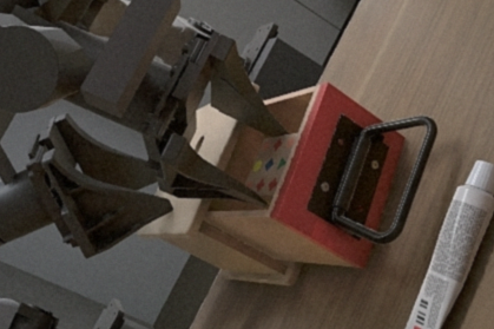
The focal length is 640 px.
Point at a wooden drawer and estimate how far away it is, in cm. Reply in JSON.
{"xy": [327, 212], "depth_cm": 46.7}
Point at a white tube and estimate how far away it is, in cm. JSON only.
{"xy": [467, 198], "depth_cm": 38.8}
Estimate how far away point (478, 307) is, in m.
0.37
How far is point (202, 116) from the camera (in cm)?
66.6
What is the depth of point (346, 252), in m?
0.47
